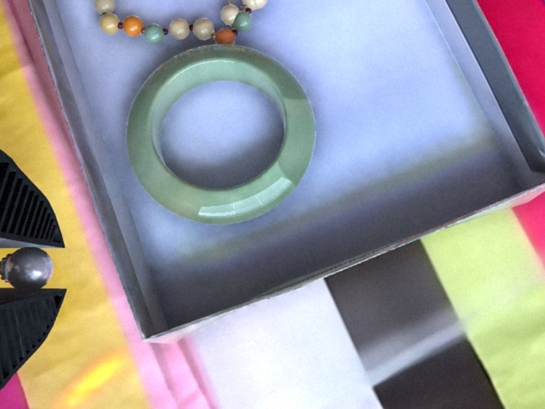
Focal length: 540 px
[request] How far away does the multicolour bead bracelet at [232, 11] sit from the point where this was shot? No need to be exact. Write numbers in words.
[reply] twenty-five centimetres
[request] Jaw opening for the green jade bangle? No need to be exact. Write numbers in words.
[reply] eight centimetres
